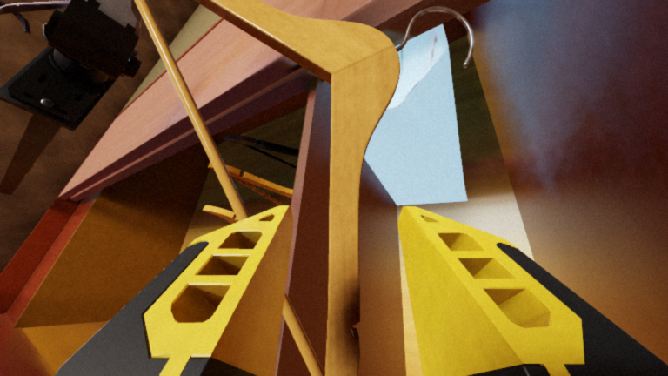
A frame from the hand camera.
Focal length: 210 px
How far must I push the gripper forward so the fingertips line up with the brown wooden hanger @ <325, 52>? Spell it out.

One hundred eleven millimetres

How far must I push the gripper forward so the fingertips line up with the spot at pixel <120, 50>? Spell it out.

Two hundred ninety-seven millimetres

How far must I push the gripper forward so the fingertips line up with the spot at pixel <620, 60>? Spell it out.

One hundred twenty-nine millimetres

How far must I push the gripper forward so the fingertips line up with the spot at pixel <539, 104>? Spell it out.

Two hundred fifty-four millimetres

